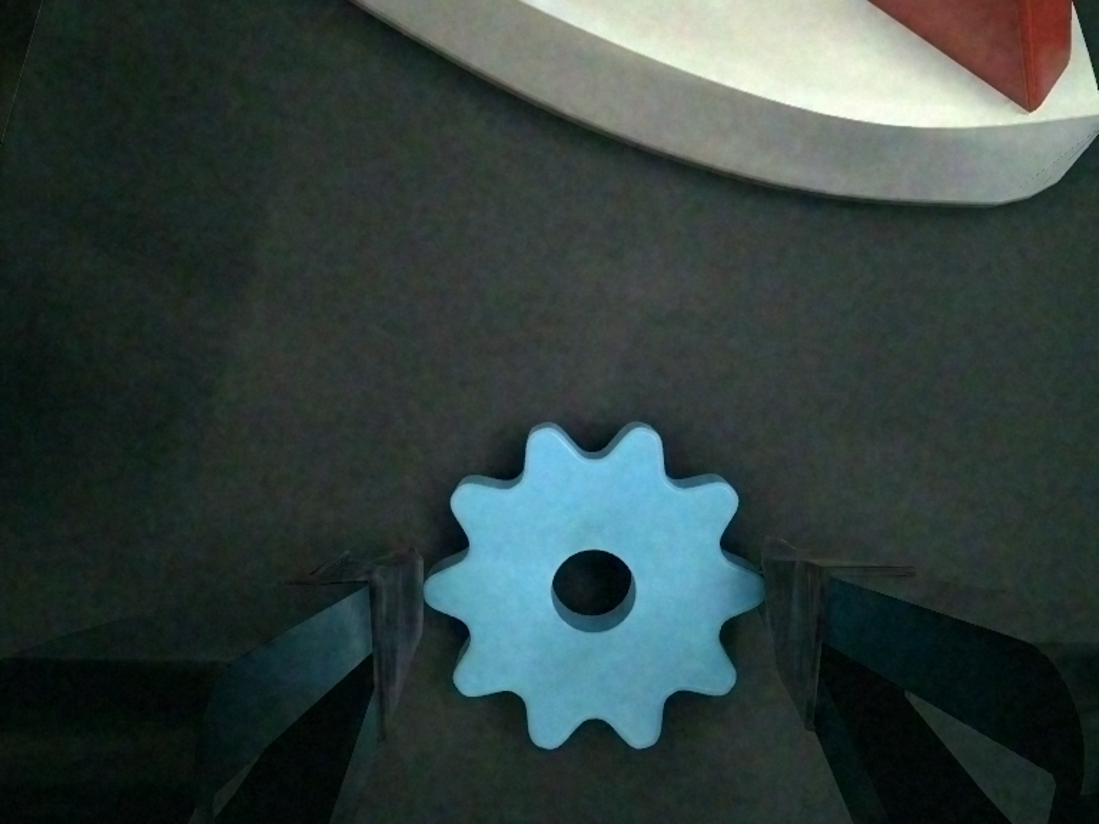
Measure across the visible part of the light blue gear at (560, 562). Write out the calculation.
Physical size ≈ 5.4 cm
Endpoints: (455, 489), (733, 684)
Size in the image = √((733 - 455)² + (684 - 489)²) = 340 px
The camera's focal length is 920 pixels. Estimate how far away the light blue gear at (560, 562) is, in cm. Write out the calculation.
Depth = focal length · physical size / size in the image = 920 · 5.4 / 340 = 14.6 cm
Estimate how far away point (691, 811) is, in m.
0.163
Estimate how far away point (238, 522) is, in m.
0.159
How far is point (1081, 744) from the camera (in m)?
0.071
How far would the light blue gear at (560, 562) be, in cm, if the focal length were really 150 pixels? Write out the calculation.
Depth = focal length · physical size / size in the image = 150 · 5.4 / 340 = 2.4 cm
